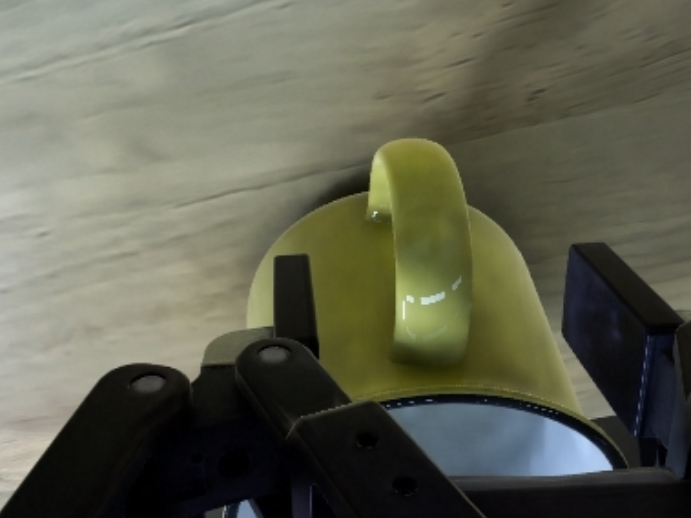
How far back from the lens is the surface at (287, 145)? Measure in meters. -> 0.228
From the surface at (496, 90), how far is the surface at (487, 259)? Measure in meters. -> 0.046
Relative to the camera, is the surface at (154, 486) nearer than the surface at (496, 90)? -> yes
Nearer to camera: the surface at (343, 400), or the surface at (101, 86)? -> surface at (343, 400)
Estimate the camera's range to the surface at (487, 259). Measure in meters. -> 0.216
I'd like the distance from the camera to the surface at (225, 55). Measure in meters. -> 0.209
